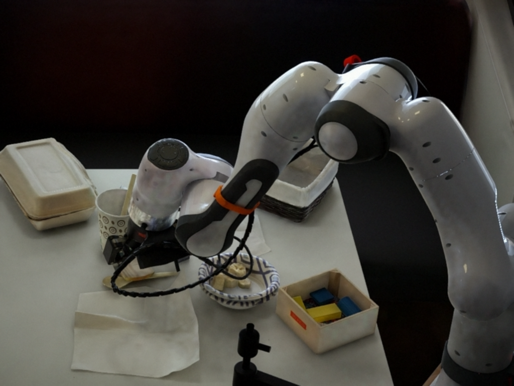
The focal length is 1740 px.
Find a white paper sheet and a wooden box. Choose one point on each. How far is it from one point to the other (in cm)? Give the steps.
White paper sheet: at (168, 319), depth ≈ 316.4 cm
Wooden box: at (296, 321), depth ≈ 315.2 cm
Offset in the image plane ≈ 23.2 cm
Depth offset = 316.4 − 315.2 = 1.2 cm
Straight-line distance = √(offset in the image plane² + depth offset²) = √(23.2² + 1.2²) = 23.2 cm
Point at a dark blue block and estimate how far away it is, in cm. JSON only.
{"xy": [325, 295], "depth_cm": 322.6}
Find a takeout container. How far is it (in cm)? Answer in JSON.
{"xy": [45, 201], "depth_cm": 330.6}
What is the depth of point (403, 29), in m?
4.016
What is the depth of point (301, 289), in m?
3.208
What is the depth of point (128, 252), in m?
3.181
